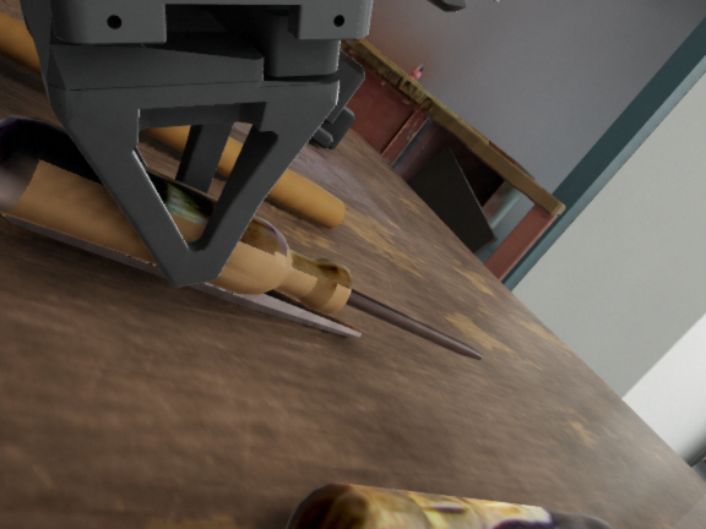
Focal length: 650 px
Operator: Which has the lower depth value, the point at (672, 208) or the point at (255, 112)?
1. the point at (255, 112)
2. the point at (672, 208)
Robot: 1. the point at (255, 112)
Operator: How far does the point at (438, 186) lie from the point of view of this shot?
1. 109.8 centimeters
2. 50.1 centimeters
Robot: 1. 109.8 centimeters
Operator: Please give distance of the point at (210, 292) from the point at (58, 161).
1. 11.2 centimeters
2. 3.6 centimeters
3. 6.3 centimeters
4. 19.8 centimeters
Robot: 1. 11.2 centimeters
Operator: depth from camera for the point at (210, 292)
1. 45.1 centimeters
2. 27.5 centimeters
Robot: 2. 27.5 centimeters
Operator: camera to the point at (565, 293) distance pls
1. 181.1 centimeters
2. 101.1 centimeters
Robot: 2. 101.1 centimeters
